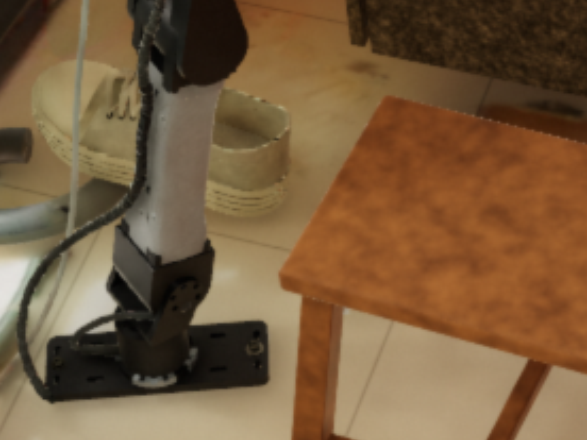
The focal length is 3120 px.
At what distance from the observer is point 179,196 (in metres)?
2.63

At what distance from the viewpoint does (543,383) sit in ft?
8.81

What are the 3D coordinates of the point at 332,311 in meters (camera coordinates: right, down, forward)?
(0.032, 0.074, 2.523)

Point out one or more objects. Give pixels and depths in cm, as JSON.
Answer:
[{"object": "small wooden stool", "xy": [481, 237], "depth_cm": 250.7}]

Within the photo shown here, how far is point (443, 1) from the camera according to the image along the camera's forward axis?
2.95m

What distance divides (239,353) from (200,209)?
0.18 m

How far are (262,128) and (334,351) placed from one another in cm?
39.1

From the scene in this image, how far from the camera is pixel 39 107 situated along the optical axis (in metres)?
2.90

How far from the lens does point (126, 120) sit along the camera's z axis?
9.394 feet

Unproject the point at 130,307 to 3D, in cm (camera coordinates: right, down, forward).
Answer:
(-14.2, 7.6, 272.7)

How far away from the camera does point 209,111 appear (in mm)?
2588

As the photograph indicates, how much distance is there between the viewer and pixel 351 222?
253.1cm

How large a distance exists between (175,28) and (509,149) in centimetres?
29.7

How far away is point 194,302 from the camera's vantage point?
8.853 ft
